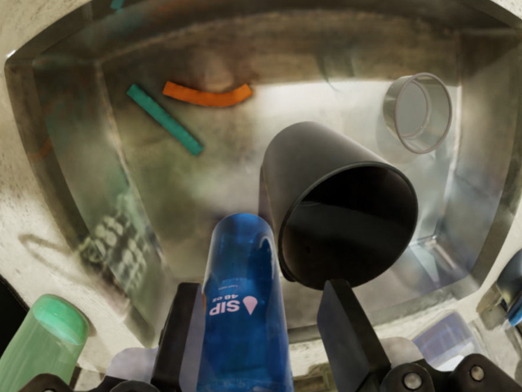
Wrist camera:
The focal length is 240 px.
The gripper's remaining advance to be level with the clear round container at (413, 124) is 23.1 cm.
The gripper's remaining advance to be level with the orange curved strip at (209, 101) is 22.4 cm.
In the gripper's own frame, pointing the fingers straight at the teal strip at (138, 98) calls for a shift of 13.4 cm to the left and 9.5 cm up.
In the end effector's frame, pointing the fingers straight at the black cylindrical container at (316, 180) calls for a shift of 3.3 cm to the right and 2.8 cm up.
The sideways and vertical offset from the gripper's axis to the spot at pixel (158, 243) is 14.3 cm to the left and 12.8 cm down.
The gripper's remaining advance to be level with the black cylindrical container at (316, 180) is 5.9 cm.
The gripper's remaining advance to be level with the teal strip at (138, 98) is 22.3 cm.
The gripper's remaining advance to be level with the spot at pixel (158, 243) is 26.9 cm.
